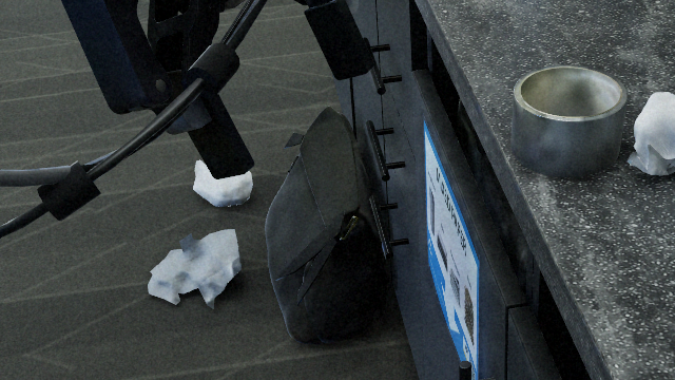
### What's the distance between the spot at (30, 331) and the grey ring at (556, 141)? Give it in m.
1.5

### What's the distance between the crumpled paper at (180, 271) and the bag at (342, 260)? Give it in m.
0.4

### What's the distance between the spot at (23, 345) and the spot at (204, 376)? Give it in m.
0.4

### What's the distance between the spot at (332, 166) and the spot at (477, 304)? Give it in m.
0.9

